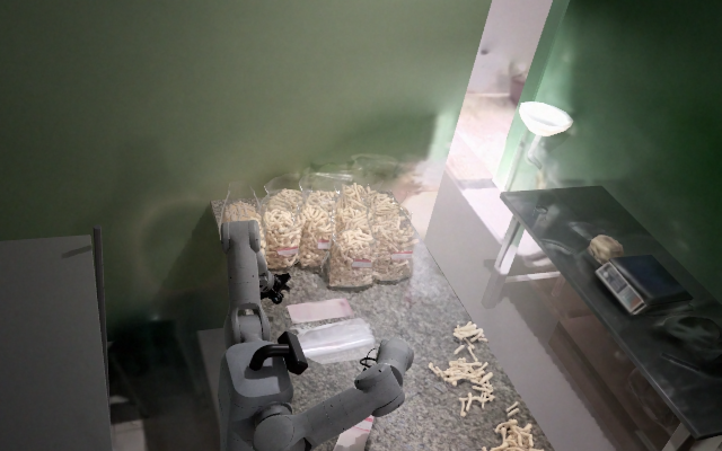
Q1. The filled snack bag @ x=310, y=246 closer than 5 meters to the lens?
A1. Yes.

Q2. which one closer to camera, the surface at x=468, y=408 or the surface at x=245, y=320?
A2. The closer one is the surface at x=245, y=320.

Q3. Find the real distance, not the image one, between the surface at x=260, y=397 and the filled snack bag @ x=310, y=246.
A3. I'd say 1.14 meters.

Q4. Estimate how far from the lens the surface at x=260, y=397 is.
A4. Somewhere near 1.88 meters.

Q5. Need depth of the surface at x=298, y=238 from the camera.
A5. 2.92 meters.

